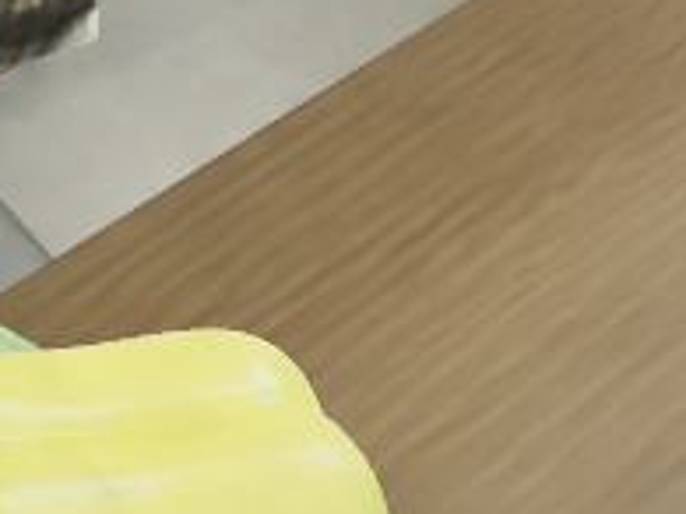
From where the picture was taken, the surface at [529, 40] is about 45.0 cm away.
In this image, the depth of the surface at [223, 40] is roughly 156.2 cm.
Comparing the surface at [434, 304] with the surface at [40, 248], the object at greater depth is the surface at [40, 248].
Comparing the surface at [286, 139] with the surface at [26, 494], the object at greater depth is the surface at [286, 139].
